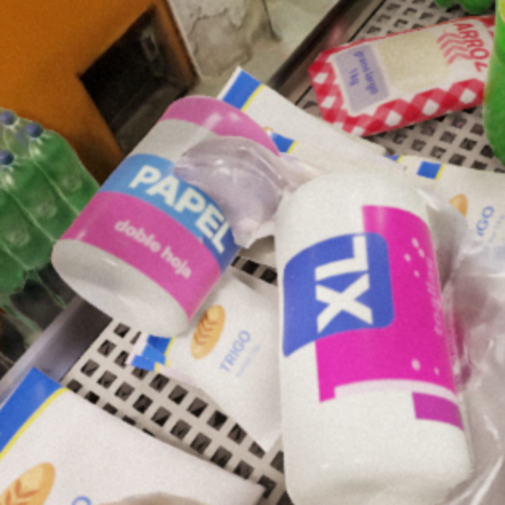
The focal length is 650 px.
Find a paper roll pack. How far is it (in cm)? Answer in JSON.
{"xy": [366, 377], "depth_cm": 33.4}
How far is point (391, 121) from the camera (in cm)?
64.4
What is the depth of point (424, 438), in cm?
32.4
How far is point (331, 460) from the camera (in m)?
0.318
